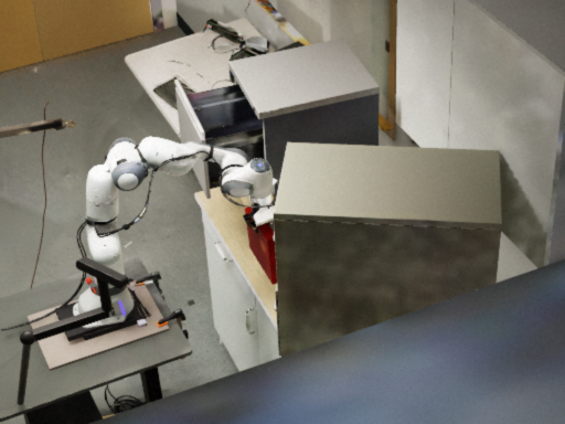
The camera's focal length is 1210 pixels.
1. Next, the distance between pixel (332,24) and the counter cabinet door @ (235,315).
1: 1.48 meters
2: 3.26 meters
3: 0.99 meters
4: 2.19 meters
1: 1.48 meters
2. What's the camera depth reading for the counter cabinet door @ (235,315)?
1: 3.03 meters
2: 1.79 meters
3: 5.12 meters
3: 5.12 meters
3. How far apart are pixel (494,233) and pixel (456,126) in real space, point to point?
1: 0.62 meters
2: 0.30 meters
1: 0.62 meters
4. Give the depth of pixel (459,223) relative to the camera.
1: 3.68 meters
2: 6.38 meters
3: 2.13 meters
1: 3.68 meters
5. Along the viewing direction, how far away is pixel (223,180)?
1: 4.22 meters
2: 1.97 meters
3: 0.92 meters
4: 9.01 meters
1: 4.22 meters
